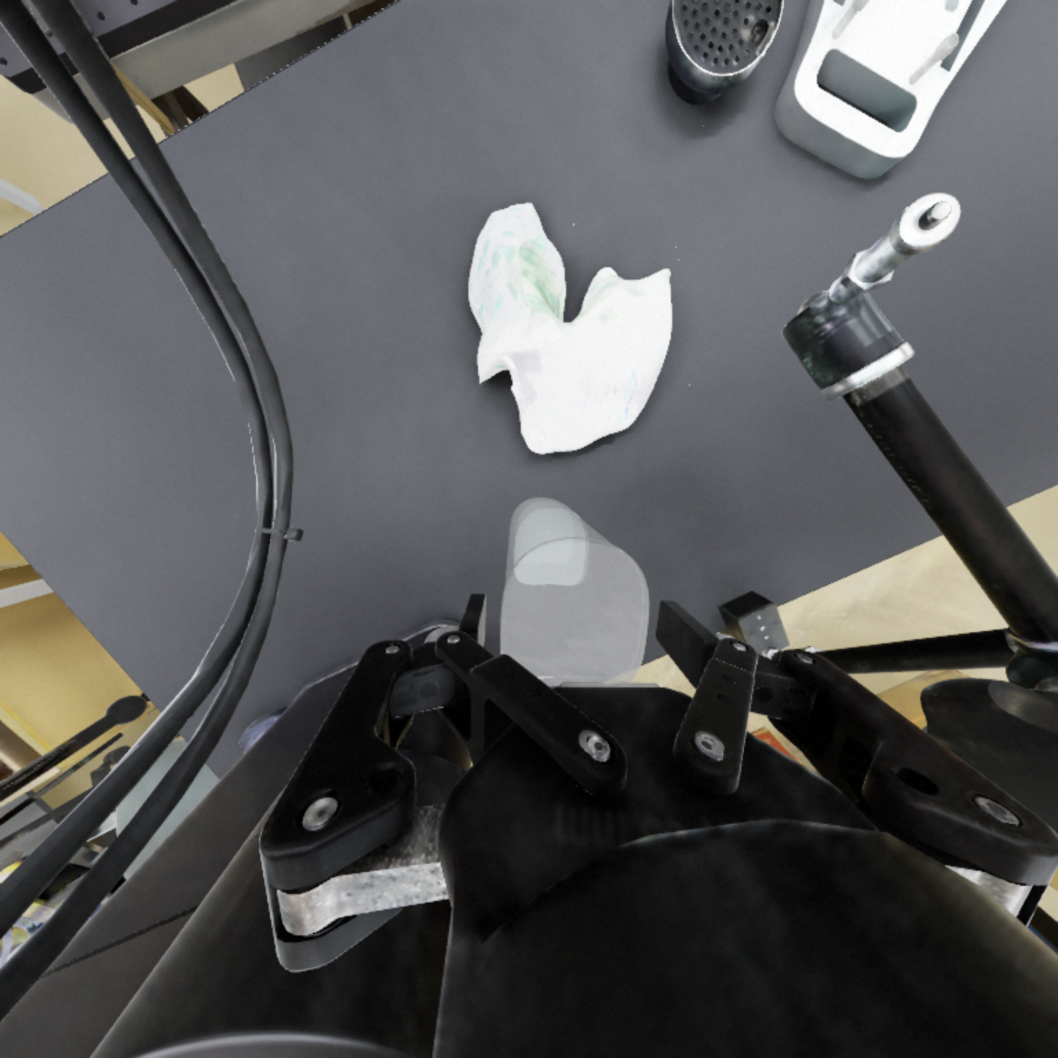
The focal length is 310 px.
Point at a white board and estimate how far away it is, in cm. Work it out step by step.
Pixel: (923, 57)
Endpoints: (807, 13), (940, 97)
Span in the image = sqrt((940 - 807)^2 + (97 - 13)^2) = 157 px
True span: about 13.8 cm
Distance from the camera = focal length * true span / span in the image = 310 * 13.8 / 157 = 27.2 cm
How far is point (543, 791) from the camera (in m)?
0.060
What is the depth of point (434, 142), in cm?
28.4
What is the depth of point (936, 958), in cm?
2.4
